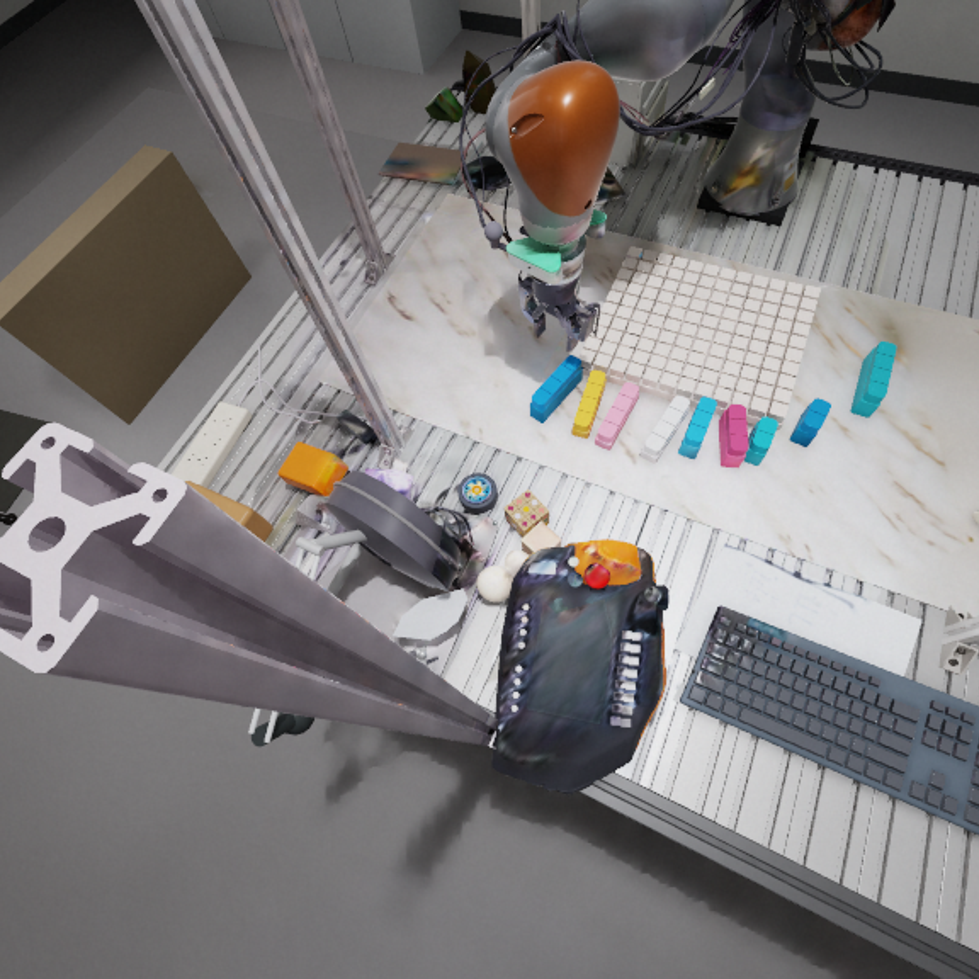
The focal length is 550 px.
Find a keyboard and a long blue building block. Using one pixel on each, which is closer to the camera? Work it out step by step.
Keyboard: at (957, 748), depth ~ 73.0 cm
Long blue building block: at (553, 393), depth ~ 99.5 cm
Depths: 73.0 < 99.5
Answer: keyboard
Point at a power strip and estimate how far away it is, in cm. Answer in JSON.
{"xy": [206, 464], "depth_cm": 103.4}
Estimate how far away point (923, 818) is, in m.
0.727
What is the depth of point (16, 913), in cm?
141.8
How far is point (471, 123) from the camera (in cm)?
146.1
